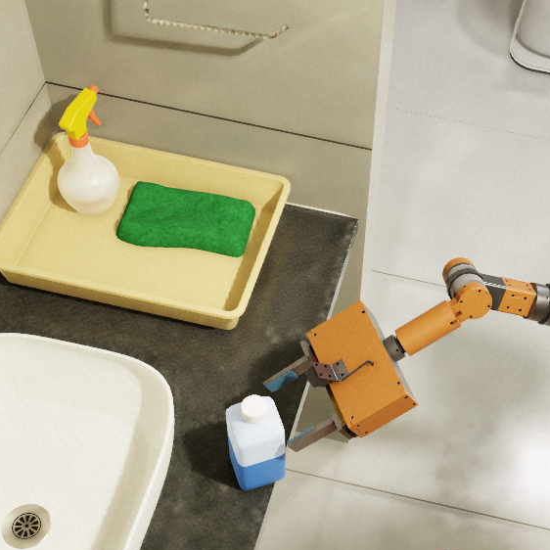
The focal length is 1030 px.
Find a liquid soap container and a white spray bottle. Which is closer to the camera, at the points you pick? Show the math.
Liquid soap container: at (258, 451), depth ≈ 134.5 cm
White spray bottle: at (93, 187), depth ≈ 164.1 cm
Compare the depths: 134.5 < 164.1
Closer to the camera: liquid soap container
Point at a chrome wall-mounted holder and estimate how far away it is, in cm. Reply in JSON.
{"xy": [174, 22], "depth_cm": 142.0}
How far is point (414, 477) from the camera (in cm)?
231.2
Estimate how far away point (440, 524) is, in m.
2.248
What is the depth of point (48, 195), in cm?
169.6
